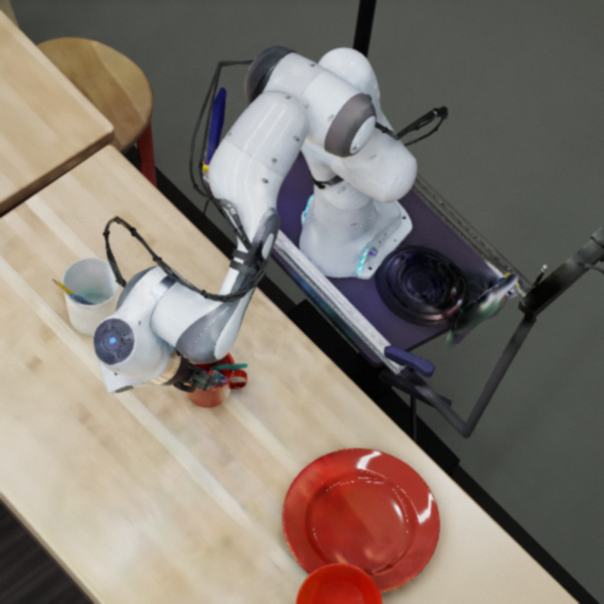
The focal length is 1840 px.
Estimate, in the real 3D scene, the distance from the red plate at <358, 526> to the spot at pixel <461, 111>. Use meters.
1.88
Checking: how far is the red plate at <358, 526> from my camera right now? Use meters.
3.09
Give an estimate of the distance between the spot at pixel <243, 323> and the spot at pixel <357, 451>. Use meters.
0.33
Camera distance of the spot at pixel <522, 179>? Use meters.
4.64
